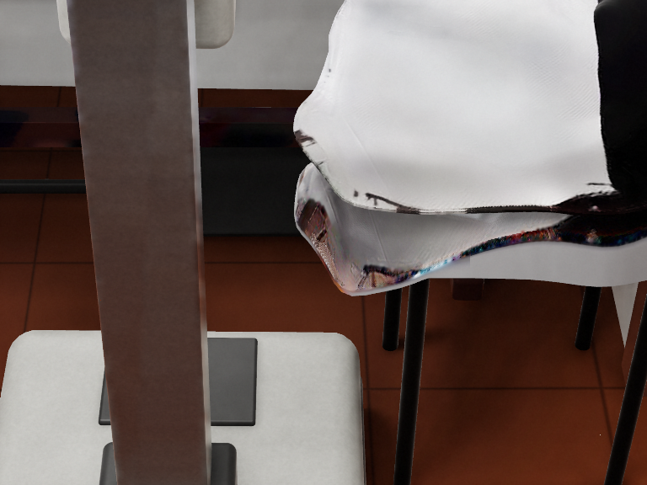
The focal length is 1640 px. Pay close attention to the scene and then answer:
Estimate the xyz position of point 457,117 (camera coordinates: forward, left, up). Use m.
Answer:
(1.867, -0.152, 0.142)

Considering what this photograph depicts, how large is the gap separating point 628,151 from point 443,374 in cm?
69.6

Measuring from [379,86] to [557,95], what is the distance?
0.206 metres

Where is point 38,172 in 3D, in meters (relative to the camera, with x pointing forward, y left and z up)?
(2.724, 0.474, 0.117)

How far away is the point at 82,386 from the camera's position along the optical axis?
2.129 meters

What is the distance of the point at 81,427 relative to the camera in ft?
6.822

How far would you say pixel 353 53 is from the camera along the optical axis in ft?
6.424

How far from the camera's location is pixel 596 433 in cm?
234.3

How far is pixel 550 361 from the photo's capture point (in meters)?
2.441

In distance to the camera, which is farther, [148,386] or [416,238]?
[416,238]

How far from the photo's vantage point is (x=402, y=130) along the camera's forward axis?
73.08 inches

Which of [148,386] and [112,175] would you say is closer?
[112,175]

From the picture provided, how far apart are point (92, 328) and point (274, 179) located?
0.395 m

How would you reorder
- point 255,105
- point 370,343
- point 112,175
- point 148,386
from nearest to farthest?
point 112,175 < point 148,386 < point 370,343 < point 255,105

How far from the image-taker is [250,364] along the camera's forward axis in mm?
2154

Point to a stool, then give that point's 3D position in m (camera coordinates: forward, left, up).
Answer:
(416, 311), at (1.986, -0.113, -0.084)

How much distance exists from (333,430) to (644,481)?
19.13 inches

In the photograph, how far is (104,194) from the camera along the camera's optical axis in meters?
1.536
